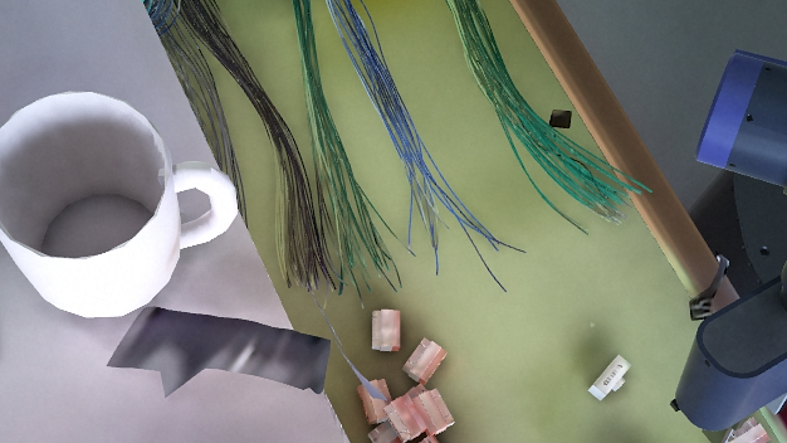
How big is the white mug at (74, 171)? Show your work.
Real size: about 9.2 cm
Endpoints: (17, 110), (170, 274)
Size in pixels = sqrt((170 - 17)^2 + (274 - 110)^2) = 224 px
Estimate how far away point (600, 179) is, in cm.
93.2
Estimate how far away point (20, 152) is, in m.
0.454
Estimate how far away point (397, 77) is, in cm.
95.3
